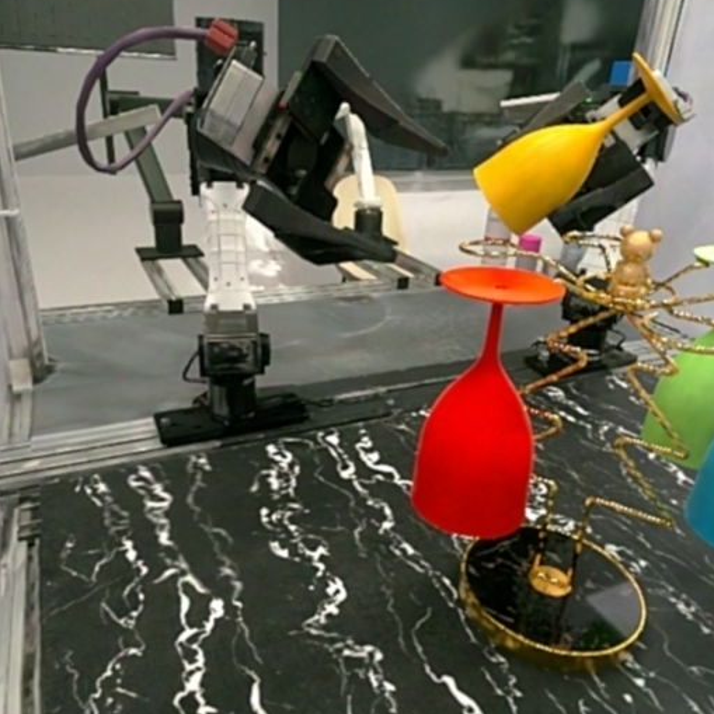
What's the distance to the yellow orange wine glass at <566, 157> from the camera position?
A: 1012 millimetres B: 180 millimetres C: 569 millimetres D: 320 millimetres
C
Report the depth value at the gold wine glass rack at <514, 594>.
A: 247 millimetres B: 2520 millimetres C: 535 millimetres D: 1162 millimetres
C
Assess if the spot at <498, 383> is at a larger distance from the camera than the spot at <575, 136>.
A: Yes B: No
B
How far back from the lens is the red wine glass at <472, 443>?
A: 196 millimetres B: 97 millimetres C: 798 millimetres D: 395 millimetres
D
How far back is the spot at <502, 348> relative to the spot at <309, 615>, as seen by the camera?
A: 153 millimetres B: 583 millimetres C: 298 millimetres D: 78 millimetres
B
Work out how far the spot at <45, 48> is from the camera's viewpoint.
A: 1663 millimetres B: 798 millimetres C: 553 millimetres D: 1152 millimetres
B
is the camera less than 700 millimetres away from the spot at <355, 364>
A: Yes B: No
B
